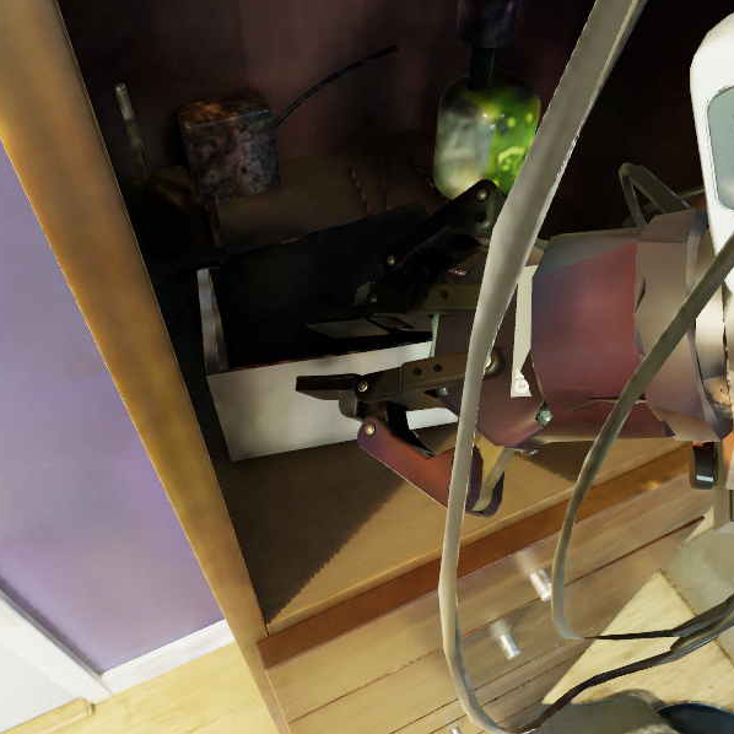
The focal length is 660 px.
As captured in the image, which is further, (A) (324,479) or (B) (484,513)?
(A) (324,479)

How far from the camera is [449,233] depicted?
0.275 m

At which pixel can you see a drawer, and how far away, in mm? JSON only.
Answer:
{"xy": [390, 633], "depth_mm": 374}

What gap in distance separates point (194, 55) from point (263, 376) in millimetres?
287

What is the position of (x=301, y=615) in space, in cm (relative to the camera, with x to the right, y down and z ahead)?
(-3.3, 12.7, 33.7)

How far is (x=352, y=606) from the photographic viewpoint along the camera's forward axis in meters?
0.346

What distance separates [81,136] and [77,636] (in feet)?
3.975

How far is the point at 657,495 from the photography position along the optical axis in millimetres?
406

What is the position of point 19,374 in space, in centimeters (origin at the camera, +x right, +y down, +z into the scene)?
(-35.3, 0.8, 66.8)

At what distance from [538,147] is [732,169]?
0.144 m

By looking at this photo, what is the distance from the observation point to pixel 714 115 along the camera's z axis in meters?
0.155

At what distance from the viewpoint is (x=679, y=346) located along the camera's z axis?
0.601ft

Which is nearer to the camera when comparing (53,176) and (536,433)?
(53,176)

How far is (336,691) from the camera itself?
41.7 centimetres

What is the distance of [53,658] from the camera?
1107mm

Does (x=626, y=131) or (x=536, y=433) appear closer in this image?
(x=536, y=433)

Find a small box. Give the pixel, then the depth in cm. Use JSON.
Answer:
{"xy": [244, 136], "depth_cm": 50.4}

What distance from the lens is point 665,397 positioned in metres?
0.191

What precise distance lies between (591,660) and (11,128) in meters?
1.503
